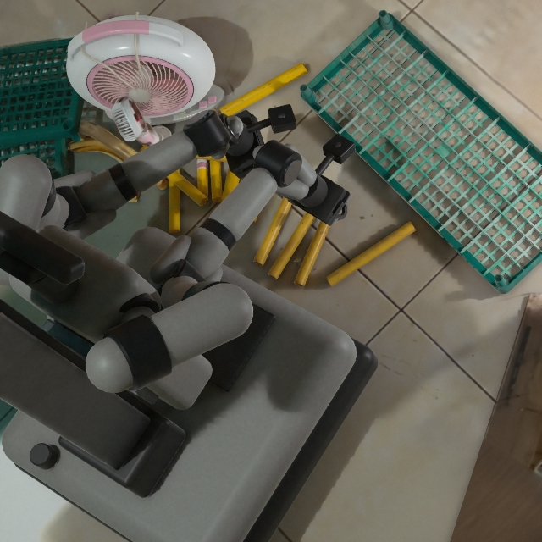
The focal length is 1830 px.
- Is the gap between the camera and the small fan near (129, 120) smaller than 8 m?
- yes
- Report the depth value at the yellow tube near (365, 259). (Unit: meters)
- around 3.2 m
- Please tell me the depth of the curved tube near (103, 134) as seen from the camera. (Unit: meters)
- around 3.4 m
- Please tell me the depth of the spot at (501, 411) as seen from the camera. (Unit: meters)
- around 3.0 m
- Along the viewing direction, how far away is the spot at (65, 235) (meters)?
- around 2.7 m
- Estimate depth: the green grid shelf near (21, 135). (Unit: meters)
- around 3.4 m
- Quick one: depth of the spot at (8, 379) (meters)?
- around 2.6 m
